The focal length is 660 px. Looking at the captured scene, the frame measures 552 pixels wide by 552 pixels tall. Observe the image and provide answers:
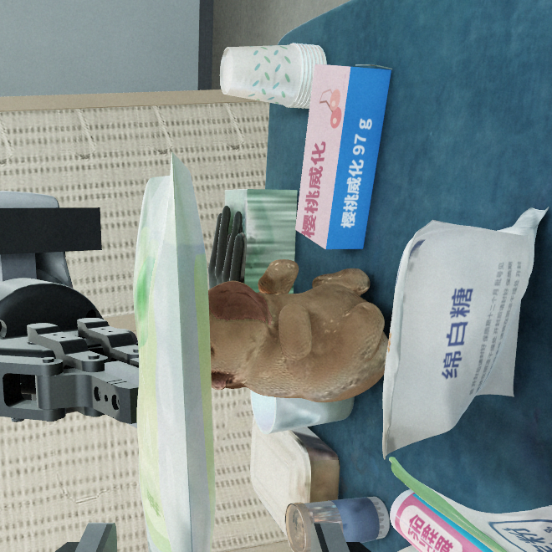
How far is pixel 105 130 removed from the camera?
1276 mm

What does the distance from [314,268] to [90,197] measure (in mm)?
564

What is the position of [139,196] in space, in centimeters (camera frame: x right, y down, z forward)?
(-26.1, -15.0, 125.0)

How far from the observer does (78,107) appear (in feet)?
4.169

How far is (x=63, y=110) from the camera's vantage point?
4.137 feet

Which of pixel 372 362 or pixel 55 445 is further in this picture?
pixel 55 445

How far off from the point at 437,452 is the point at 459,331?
0.220m

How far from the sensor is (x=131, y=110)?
1311mm

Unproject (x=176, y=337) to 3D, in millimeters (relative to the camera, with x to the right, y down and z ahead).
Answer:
(-27, 16, 172)

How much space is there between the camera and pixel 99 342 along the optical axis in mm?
309

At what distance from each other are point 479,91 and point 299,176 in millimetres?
353

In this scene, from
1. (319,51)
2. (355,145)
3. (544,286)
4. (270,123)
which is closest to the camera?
(544,286)

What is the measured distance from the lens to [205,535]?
7.98 inches

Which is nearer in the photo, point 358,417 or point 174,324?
point 174,324

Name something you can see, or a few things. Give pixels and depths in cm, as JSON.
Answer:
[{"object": "brown capybara plush", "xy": [304, 345], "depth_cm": 59.9}, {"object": "green plastic packet", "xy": [184, 318], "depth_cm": 17.6}]

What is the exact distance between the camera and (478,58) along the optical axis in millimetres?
549

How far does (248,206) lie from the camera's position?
85.3 cm

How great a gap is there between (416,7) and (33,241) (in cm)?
43.5
